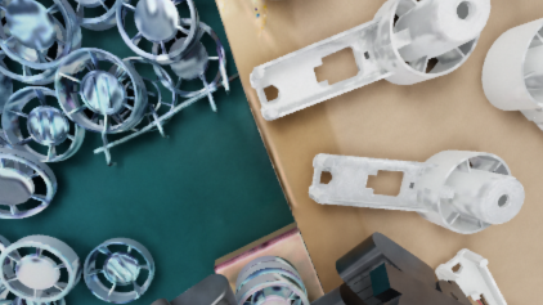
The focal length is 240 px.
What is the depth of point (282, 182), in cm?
12.0
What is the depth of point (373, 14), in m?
0.106
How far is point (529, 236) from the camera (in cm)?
14.0
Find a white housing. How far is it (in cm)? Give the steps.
Position in the image: (439, 191)
Endpoints: (309, 192), (524, 192)
Apparent size = 524 - 309 = 215 px
Actual size ≈ 8.8 cm
Distance from the camera = focal length * actual size / apparent size = 240 * 8.8 / 215 = 9.8 cm
